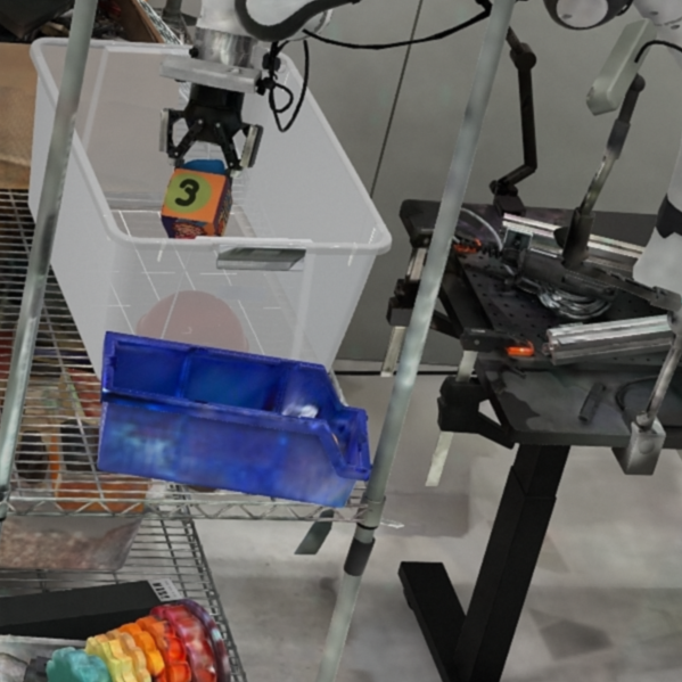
1. what depth is pixel (411, 238) at
Give it in feet.
14.7
2. what depth is the blue plastic bin @ (158, 427) at
Give it in feet.
12.8
3. what depth is the multicoloured toy block @ (190, 203) at
Give it in feet.
13.9
4. what depth is pixel (43, 266) at
Give it in feet.
12.1
5. what depth is pixel (366, 163) at
Give it in feet.
17.8
